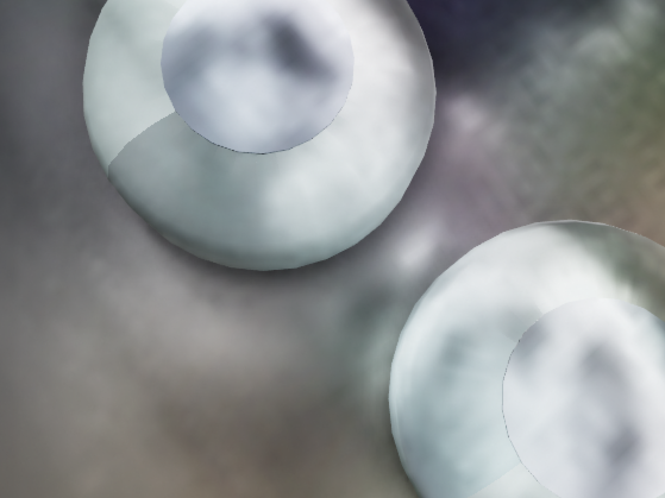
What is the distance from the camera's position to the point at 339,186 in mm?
134

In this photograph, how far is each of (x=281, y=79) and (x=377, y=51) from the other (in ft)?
0.060

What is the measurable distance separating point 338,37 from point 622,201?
0.073 m

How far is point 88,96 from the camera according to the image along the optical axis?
0.139 meters

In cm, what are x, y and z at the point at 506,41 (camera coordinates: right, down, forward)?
(3.9, -4.7, 16.8)

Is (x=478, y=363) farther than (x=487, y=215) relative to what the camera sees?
No

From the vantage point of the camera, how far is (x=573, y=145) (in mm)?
164

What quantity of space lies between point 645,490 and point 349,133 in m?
0.079

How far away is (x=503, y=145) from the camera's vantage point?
16.4cm

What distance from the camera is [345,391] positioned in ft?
0.506

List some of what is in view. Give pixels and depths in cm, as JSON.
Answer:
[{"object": "round whitish disc", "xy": [246, 133], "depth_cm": 13.3}]

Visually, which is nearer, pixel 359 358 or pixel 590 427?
pixel 590 427

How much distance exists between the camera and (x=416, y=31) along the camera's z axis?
0.469ft

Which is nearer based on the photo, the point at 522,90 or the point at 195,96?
the point at 195,96

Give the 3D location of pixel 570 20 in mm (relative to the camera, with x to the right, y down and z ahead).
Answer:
(54, -52, 169)

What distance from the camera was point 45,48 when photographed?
0.164 metres

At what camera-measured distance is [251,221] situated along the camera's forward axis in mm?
134

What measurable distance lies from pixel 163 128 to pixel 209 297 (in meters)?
0.039
